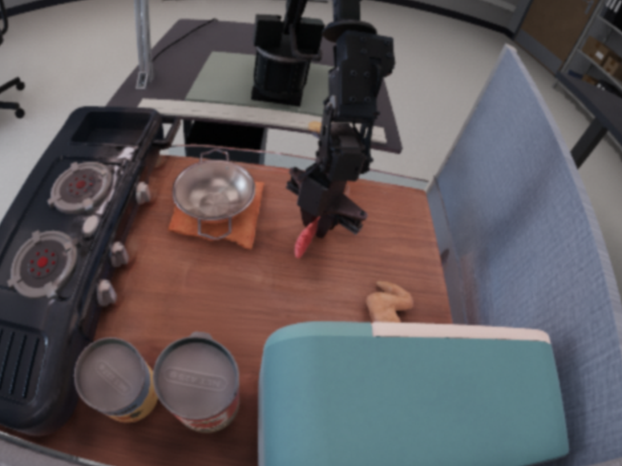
1. Not the pixel distance, the real one: how far is pixel (35,290) from the black toy stove near (31,373)?
approx 8.5 cm
2. how far pixel (185,390) from the silver pan near (210,203)
Close to 25.2 cm.
3. Which one is closer to the lens, the tomato sauce can near (196,364) or pixel (43,178), in this image?
The closer one is the tomato sauce can near (196,364).
4. Which one is more distant from the lens: the chicken wing near (398,296) or the black toy stove near (31,373)?
The chicken wing is deeper.
5. how far between the chicken wing near (398,296) and the tomato sauce can near (196,364)
Close to 23.0 cm.
6. Need depth of the silver pan near (210,203) from the camera.
Depth: 44.2 cm.
7. nearer the camera? pixel (43,272) or pixel (297,340)
Pixel (297,340), by the look of it.
